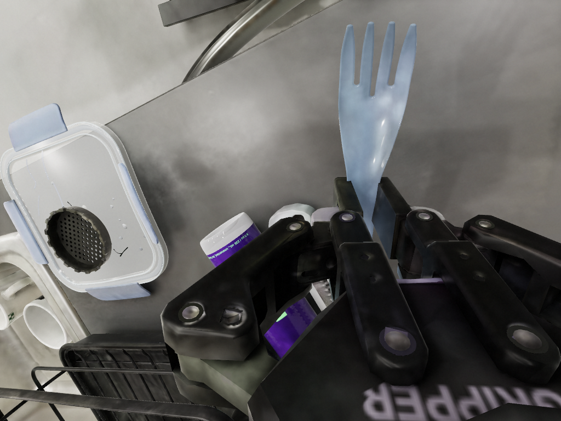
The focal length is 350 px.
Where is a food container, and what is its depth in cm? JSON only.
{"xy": [66, 175], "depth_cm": 34.9}
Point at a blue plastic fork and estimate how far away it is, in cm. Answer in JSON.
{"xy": [371, 139], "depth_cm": 15.1}
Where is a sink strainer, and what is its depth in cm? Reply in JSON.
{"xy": [64, 240], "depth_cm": 37.7}
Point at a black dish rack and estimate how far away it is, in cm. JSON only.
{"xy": [187, 413], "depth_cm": 23.6}
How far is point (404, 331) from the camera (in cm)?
7.2
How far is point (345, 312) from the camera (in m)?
0.087
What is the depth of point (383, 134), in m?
0.148
